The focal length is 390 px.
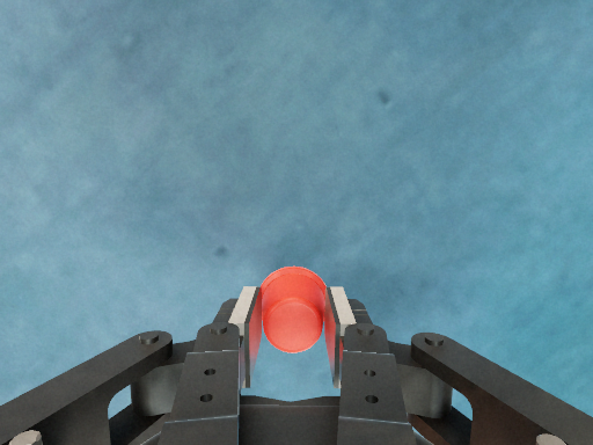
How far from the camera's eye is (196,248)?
215mm

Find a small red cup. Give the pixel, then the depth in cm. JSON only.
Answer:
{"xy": [297, 326], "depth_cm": 14.6}

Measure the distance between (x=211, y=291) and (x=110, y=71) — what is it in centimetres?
12.7

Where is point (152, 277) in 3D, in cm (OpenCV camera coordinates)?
(-8.1, 3.1, 21.8)

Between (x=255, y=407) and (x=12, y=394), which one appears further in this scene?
(x=12, y=394)

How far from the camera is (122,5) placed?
0.195 metres

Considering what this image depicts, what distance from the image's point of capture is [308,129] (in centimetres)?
20.3

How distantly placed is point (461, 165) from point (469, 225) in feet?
0.108

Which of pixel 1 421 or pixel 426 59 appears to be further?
pixel 426 59

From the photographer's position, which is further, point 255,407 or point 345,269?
point 345,269

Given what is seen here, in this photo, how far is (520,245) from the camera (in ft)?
0.694

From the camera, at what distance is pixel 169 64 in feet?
0.654

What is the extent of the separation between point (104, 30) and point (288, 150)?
0.363 feet

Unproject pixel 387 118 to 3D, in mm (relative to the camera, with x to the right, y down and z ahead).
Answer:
(47, -54, 202)

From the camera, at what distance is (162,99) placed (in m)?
0.202

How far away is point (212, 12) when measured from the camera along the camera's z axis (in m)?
0.195

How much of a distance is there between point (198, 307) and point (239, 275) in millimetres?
30

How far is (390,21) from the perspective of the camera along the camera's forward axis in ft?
0.638
